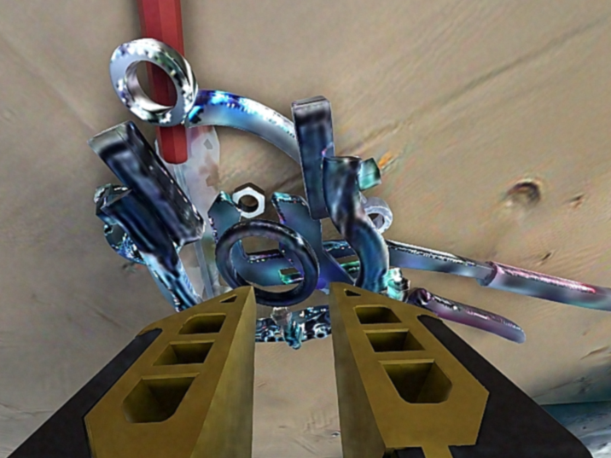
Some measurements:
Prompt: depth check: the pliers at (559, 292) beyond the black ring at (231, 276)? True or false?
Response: true

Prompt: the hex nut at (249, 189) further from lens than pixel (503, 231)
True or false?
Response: false

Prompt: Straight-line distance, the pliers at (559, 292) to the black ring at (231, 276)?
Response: 6.7 in

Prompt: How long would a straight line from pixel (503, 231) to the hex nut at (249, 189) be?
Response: 5.6 in

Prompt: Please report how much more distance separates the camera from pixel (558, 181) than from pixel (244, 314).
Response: 2.2 in

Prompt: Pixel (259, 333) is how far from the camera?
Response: 5.5 in

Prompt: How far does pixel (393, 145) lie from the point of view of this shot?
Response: 4.3 in

